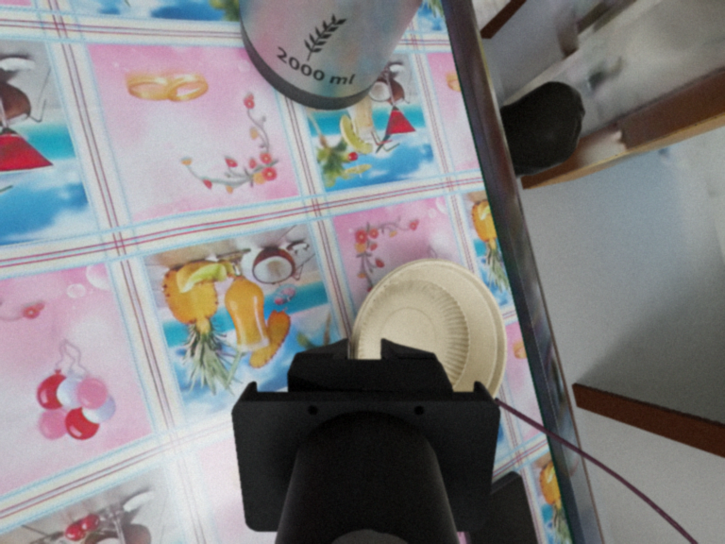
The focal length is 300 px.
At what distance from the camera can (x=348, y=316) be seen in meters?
0.268

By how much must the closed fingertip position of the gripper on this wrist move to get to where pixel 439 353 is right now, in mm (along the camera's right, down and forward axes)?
(75, 27, 78)

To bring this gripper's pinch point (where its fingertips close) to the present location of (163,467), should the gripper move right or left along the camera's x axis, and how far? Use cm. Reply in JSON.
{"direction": "left", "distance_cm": 14.3}

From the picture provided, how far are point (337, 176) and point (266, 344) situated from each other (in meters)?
0.160

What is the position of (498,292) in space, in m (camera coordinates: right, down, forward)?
(0.150, 0.022, 0.329)

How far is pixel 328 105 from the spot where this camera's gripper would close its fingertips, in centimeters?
21.0

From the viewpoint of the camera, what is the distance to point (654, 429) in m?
1.139

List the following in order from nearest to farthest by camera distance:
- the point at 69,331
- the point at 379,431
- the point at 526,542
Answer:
the point at 379,431 < the point at 69,331 < the point at 526,542

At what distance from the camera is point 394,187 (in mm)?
293

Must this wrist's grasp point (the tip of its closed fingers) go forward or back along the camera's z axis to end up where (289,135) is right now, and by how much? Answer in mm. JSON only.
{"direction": "forward", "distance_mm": 42}

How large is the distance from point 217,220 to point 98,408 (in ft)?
0.496

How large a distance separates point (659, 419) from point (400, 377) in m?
1.561

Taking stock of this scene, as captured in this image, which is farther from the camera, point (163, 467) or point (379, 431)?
point (163, 467)

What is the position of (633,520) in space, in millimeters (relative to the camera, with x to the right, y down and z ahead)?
(1209, 1109, 1330)

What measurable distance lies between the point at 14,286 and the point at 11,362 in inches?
1.88

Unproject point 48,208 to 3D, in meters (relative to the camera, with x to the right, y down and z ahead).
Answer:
(-0.211, -0.043, 0.200)

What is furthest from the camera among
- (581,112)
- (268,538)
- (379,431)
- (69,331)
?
(581,112)

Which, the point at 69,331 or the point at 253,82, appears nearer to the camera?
the point at 69,331

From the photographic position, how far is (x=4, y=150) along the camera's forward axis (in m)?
0.195

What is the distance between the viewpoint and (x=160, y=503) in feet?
0.688

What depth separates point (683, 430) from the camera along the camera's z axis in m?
1.056

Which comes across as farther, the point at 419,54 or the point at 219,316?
the point at 419,54

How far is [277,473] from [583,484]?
15.63 inches

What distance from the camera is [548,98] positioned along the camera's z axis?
39.41 inches

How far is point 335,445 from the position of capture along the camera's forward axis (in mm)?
99

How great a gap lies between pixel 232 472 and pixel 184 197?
0.698ft

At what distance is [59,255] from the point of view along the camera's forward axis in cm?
20.1
